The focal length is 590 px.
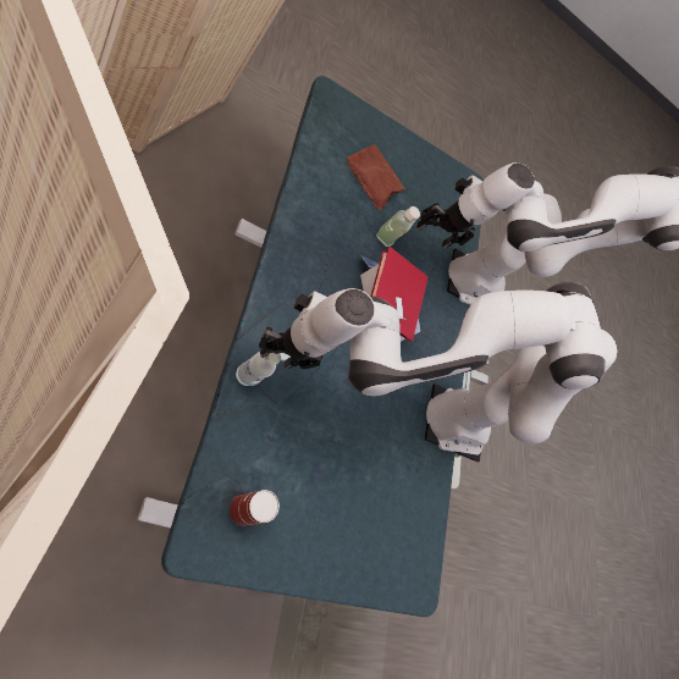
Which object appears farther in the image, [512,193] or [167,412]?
[167,412]

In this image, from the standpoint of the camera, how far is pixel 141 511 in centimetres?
191.6

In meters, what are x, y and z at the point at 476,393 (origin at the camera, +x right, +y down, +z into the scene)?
(0.364, 0.143, 1.542)

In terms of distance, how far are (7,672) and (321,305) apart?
139.1 centimetres

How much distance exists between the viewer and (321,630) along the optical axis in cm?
211.6

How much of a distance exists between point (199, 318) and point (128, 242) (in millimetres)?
1915

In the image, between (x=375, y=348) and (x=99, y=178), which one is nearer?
(x=99, y=178)

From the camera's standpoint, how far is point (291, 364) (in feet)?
4.25

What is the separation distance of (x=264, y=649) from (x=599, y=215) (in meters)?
1.70

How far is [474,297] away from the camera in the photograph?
6.267 feet

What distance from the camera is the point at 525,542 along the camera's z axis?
2.73 meters

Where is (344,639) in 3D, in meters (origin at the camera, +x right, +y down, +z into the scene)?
(0.024, 1.073, 2.150)

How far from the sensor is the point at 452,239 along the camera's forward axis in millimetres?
1571

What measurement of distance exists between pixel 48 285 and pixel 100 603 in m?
1.55

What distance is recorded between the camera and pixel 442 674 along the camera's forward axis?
2309 mm

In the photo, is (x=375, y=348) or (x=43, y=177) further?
(x=375, y=348)

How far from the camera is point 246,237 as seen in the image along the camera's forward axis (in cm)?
240.8
